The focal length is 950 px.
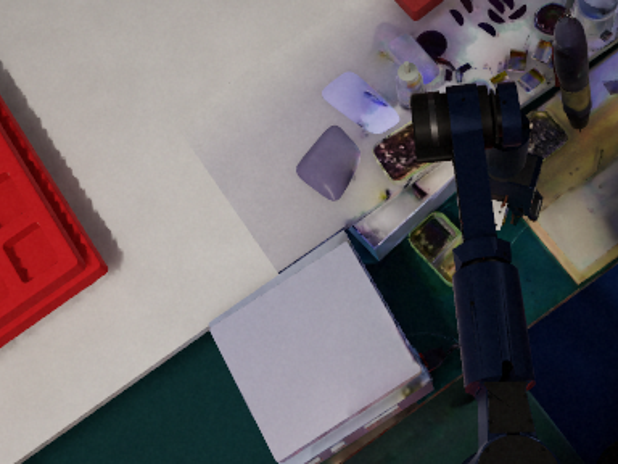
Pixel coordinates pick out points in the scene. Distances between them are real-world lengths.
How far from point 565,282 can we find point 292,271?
359mm

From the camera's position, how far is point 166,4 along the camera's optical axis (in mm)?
1363

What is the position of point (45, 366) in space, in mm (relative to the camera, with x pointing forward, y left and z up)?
(1244, 342, -175)

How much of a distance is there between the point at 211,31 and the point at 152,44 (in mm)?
87

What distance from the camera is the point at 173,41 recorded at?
4.412 feet

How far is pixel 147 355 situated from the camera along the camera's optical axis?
1.226 metres

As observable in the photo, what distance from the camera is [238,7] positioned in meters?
1.342

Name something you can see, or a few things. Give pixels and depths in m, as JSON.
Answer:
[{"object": "white box", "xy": [316, 319], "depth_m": 1.147}, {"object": "translucent rounded rectangle", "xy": [350, 103], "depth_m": 1.269}]

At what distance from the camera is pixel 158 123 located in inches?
51.72

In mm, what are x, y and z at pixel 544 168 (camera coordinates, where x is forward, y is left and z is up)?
(1287, -318, 86)

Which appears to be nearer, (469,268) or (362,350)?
(469,268)

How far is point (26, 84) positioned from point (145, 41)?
182 mm

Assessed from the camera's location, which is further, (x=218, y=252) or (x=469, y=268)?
(x=218, y=252)

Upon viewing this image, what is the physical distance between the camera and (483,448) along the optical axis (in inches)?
30.16

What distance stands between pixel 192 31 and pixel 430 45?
0.335 meters

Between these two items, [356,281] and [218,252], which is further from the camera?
[218,252]

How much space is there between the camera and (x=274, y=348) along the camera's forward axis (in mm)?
1146

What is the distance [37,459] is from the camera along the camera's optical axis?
1.296m
